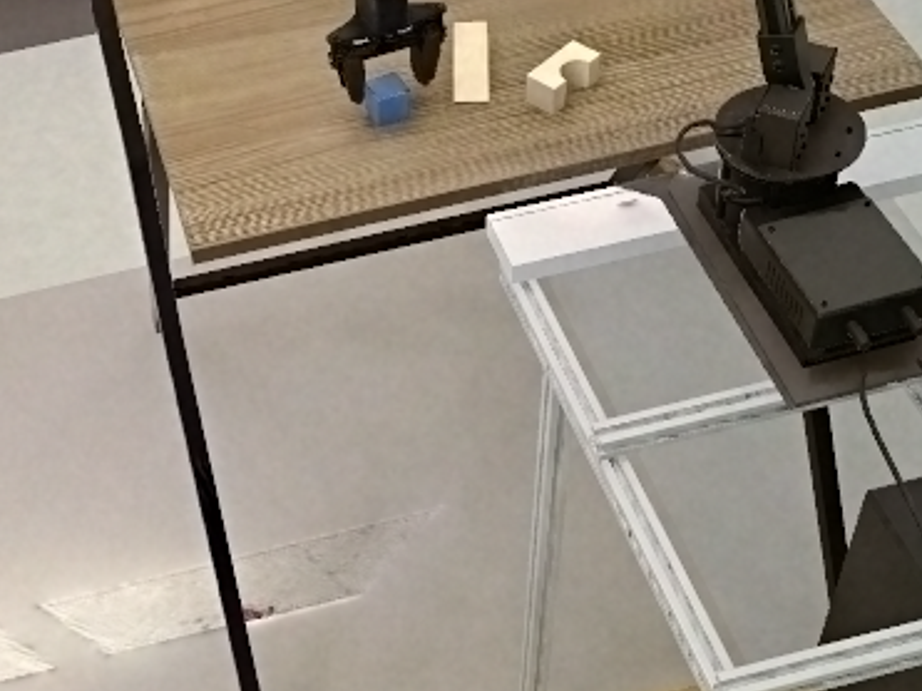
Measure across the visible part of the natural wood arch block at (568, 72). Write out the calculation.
Physical span ~ 6.9 cm
Endpoints: (529, 103), (595, 52)
Apparent span = sqrt((595 - 529)**2 + (103 - 52)**2) = 83 px
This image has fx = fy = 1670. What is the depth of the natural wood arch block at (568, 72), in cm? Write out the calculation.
Depth = focal length * physical span / apparent span = 1670 * 6.9 / 83 = 138.8 cm
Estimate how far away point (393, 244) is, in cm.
217.6
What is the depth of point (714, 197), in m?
1.277
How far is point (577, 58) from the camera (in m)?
1.396
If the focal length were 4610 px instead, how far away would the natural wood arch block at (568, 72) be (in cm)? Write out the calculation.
Depth = focal length * physical span / apparent span = 4610 * 6.9 / 83 = 383.2 cm
